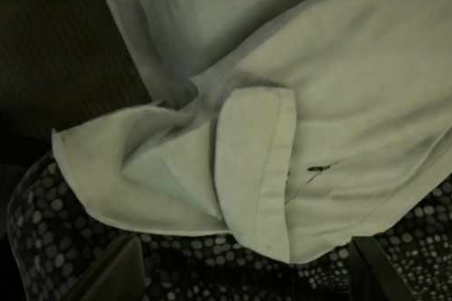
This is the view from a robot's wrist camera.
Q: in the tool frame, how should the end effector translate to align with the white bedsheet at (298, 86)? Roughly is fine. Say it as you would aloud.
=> right: three centimetres, then up: five centimetres
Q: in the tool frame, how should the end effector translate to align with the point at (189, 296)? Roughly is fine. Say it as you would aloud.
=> left: five centimetres, then down: ten centimetres
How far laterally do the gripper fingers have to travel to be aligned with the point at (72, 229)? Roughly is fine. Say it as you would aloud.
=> left: fourteen centimetres
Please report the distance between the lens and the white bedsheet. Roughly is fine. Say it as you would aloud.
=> nineteen centimetres
